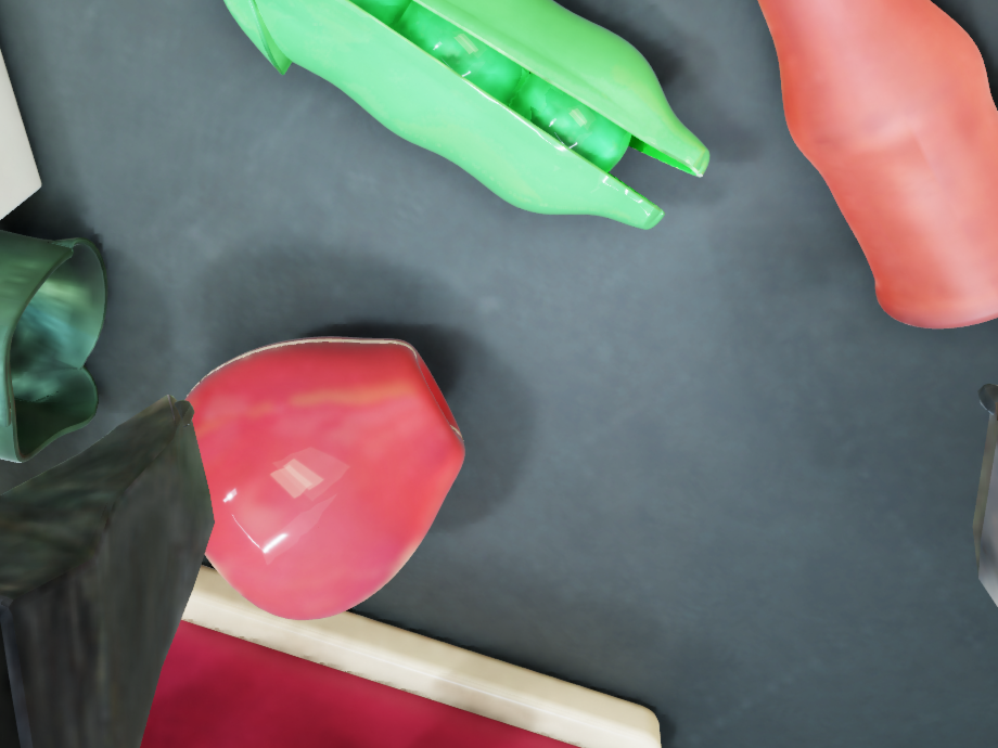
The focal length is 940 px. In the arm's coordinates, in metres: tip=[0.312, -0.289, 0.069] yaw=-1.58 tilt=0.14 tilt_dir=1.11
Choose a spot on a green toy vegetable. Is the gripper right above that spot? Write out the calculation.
Green toy vegetable: pixel (483, 137)
Where the gripper would land: (574, 106)
Error right in the picture ≈ -0.014 m
Error up in the picture ≈ -0.005 m
Picture right, in the arm's axes = (cos(yaw), sin(yaw)) = (cos(-1.58), sin(-1.58)) = (-0.009, -1.000)
Picture up, in the arm's axes = (-sin(yaw), cos(yaw)) = (1.000, -0.009)
Move = error right × picture right + error up × picture up = -0.014 × (-0.009, -1.000) + (-0.005) × (1.000, -0.009) = (-0.005, 0.014) m
Target = tip + move = (0.312, -0.289) + (-0.005, 0.014) = (0.307, -0.275) m
Length of the move = √((-0.005)² + 0.014²) = 0.015 m
Lined up (within 0.02 m)? 0.015 < 0.02, so yes
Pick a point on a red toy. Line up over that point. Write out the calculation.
Red toy: pixel (919, 85)
Where the gripper would land: (574, 106)
Error right in the picture ≈ 0.051 m
Error up in the picture ≈ 0.006 m
Picture right, in the arm's axes = (cos(yaw), sin(yaw)) = (cos(-1.58), sin(-1.58)) = (-0.009, -1.000)
Picture up, in the arm's axes = (-sin(yaw), cos(yaw)) = (1.000, -0.009)
Move = error right × picture right + error up × picture up = 0.051 × (-0.009, -1.000) + 0.006 × (1.000, -0.009) = (0.006, -0.051) m
Target = tip + move = (0.312, -0.289) + (0.006, -0.051) = (0.318, -0.340) m
Length of the move = √(0.006² + (-0.051)²) = 0.051 m
Lined up before the move (within 0.02 m)? 0.051 ≥ 0.02, so no
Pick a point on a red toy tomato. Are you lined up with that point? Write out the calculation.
Red toy tomato: pixel (354, 507)
Where the gripper would land: (574, 106)
Error right in the picture ≈ -0.034 m
Error up in the picture ≈ -0.068 m
Picture right, in the arm's axes = (cos(yaw), sin(yaw)) = (cos(-1.58), sin(-1.58)) = (-0.009, -1.000)
Picture up, in the arm's axes = (-sin(yaw), cos(yaw)) = (1.000, -0.009)
Move = error right × picture right + error up × picture up = -0.034 × (-0.009, -1.000) + (-0.068) × (1.000, -0.009) = (-0.068, 0.035) m
Target = tip + move = (0.312, -0.289) + (-0.068, 0.035) = (0.244, -0.254) m
Length of the move = √((-0.068)² + 0.035²) = 0.076 m
Lined up (within 0.02 m)? 0.076 ≥ 0.02, so no
